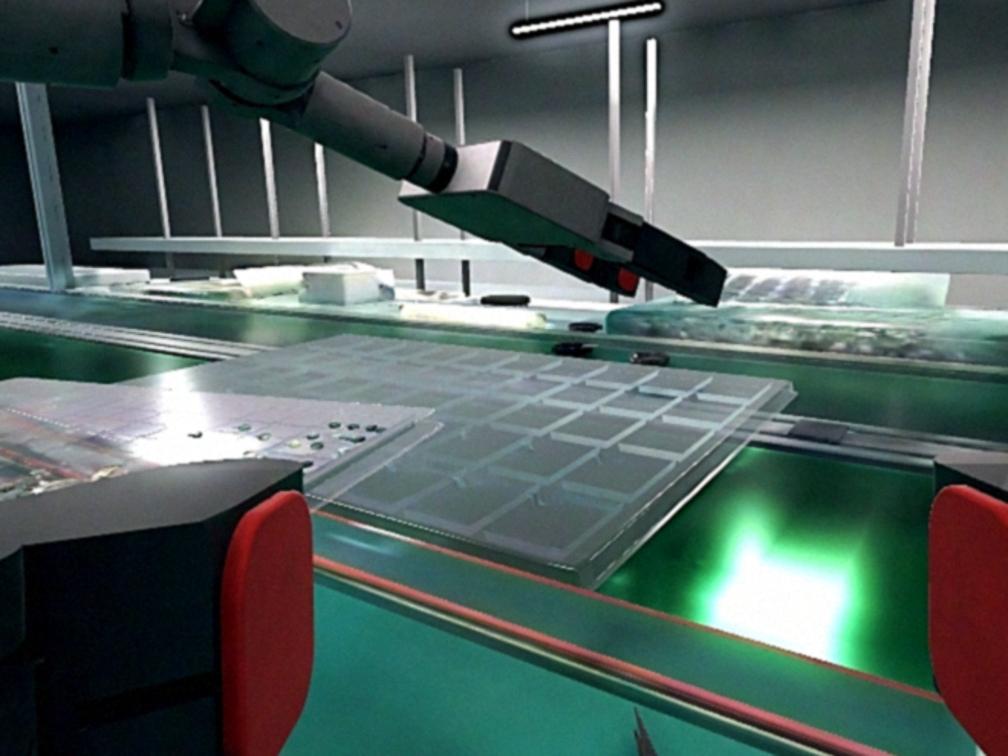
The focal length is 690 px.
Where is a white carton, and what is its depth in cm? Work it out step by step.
Position in the image: (312, 290)
Opposite edges: (245, 288), (392, 281)
Size in pixels = √((392 − 245)² + (288 − 281)²) = 147 px
Physical size ≈ 27.0 cm
Depth = focal length × physical size / size in pixels = 690 × 27.0 / 147 = 126.7 cm
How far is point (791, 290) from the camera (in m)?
0.962
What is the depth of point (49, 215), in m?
1.561
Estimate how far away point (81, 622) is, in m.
0.072
